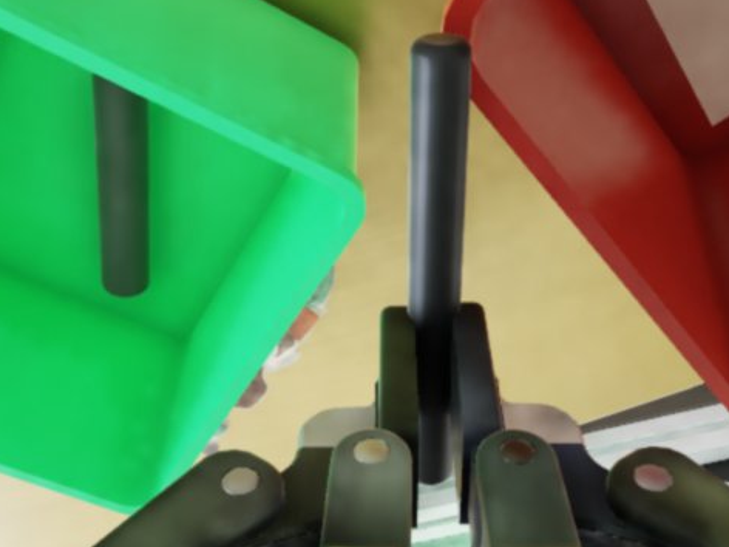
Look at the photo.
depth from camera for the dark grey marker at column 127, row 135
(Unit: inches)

roughly 10 in

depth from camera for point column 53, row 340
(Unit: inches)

roughly 12 in

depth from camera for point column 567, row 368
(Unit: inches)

roughly 13 in

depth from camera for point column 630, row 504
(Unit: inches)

roughly 5 in

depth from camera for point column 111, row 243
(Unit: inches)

roughly 11 in

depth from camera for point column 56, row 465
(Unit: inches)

roughly 11 in

